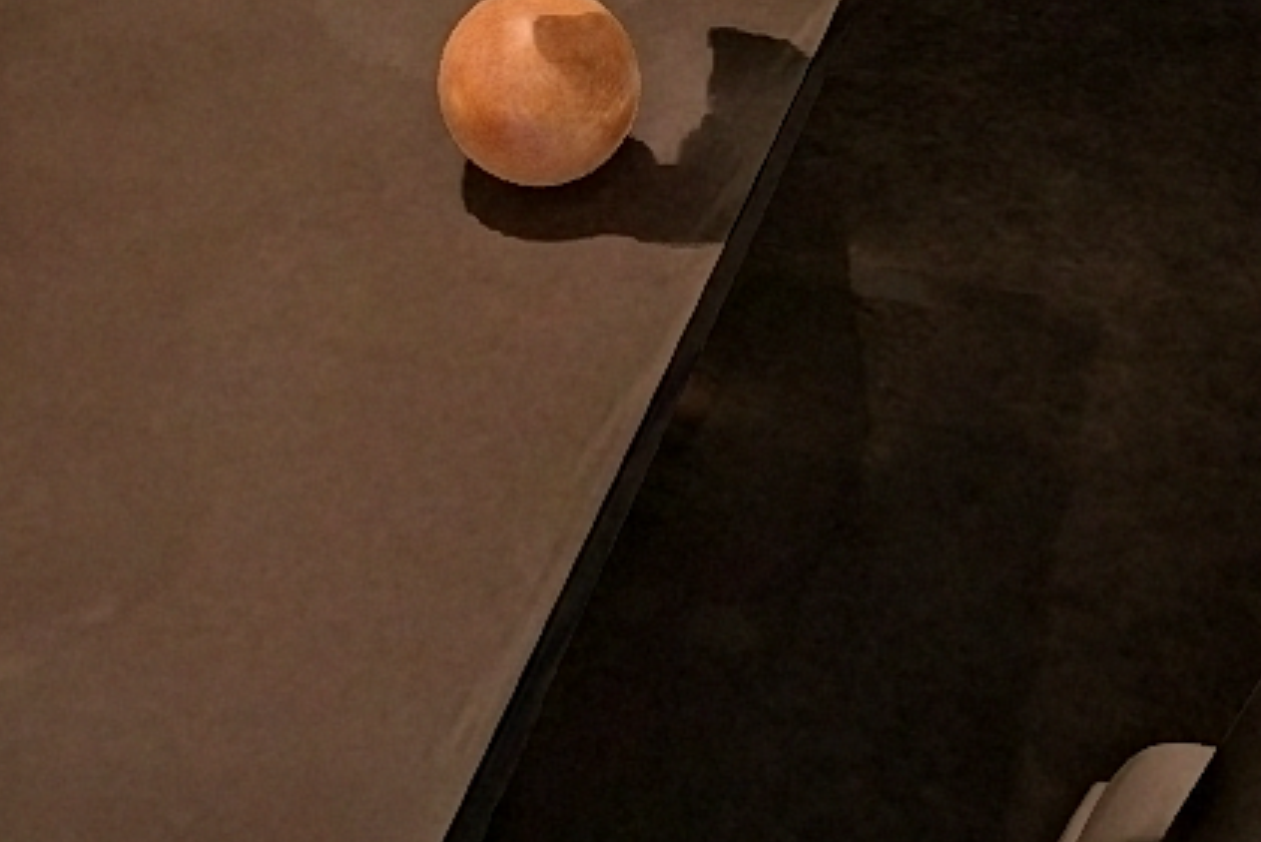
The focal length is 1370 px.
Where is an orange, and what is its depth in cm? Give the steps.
Location: (552, 106)
Edges: (449, 129), (628, 40)
Size in the image = √((628 - 449)² + (129 - 40)²) = 200 px
Physical size ≈ 8.3 cm
Depth = focal length · physical size / size in the image = 1370 · 8.3 / 200 = 56.9 cm
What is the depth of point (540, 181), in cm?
58.0
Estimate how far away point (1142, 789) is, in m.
1.00
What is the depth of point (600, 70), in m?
0.55
